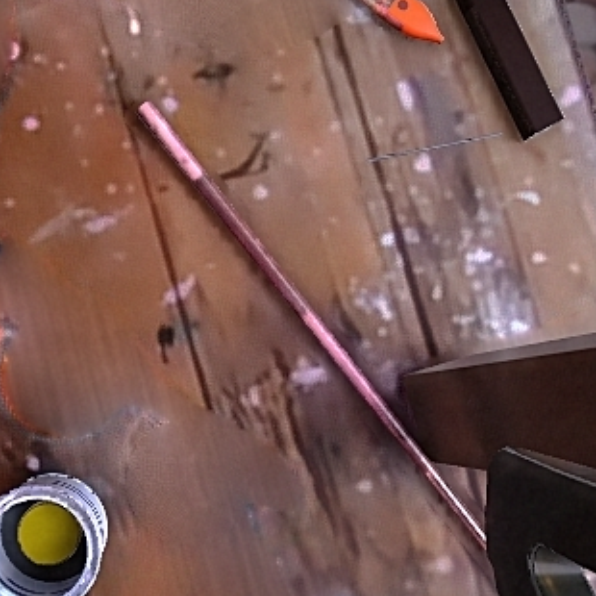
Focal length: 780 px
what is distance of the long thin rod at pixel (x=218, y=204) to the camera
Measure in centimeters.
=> 40.4
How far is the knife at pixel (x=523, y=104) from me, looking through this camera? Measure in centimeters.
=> 44.0
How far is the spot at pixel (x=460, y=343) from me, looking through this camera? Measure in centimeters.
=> 42.9
